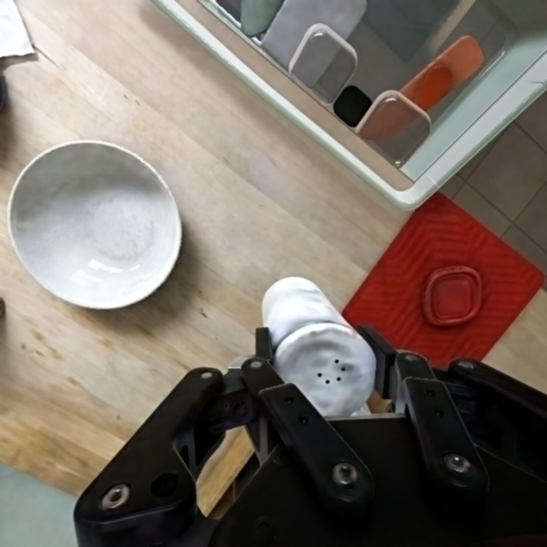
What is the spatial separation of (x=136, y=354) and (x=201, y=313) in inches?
3.48

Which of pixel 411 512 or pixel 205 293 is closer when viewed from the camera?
pixel 411 512

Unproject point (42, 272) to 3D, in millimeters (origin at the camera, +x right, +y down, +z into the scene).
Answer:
(-210, -1, 268)

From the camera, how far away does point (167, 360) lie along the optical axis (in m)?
0.340

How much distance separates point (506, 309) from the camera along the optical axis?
35.8cm

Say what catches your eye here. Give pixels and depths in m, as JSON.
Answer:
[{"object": "clear plastic tub", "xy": [324, 50], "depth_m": 0.286}, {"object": "white bowl", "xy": [111, 244], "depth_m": 0.303}, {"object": "red lid", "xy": [449, 306], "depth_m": 0.341}, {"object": "large orange lid", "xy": [457, 59], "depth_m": 0.304}]

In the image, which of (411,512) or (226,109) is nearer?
(411,512)

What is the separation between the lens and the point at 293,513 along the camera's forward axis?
6.1 centimetres

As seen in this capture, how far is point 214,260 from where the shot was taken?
0.323m

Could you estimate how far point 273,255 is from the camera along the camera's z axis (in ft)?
1.073

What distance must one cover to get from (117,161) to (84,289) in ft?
0.411

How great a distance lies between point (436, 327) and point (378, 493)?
338mm

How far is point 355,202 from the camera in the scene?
0.323m

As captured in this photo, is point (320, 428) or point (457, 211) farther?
point (457, 211)

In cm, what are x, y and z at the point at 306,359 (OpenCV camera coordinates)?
(1.5, 3.9, 13.4)

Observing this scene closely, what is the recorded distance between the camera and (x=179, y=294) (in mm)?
327

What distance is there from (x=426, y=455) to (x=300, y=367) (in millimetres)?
70

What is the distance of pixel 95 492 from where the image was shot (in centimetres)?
6.3
